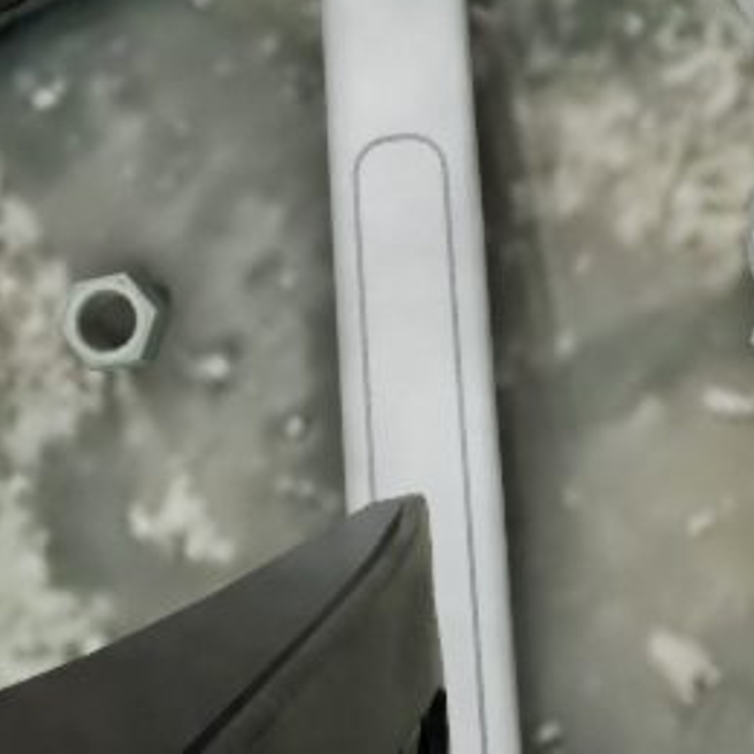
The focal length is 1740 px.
In camera coordinates, the silver ring spanner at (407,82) has a depth of twenty-seven centimetres.
Moving straight along its axis, the tool tip reaches the level of the grey nut after sixteen centimetres.
The lateral correction needed for the silver ring spanner is to the left.
The surface at (126,181) lies roughly twenty centimetres from the fingertips.
The off-center distance of the grey nut from the gripper centerline is nine centimetres left.
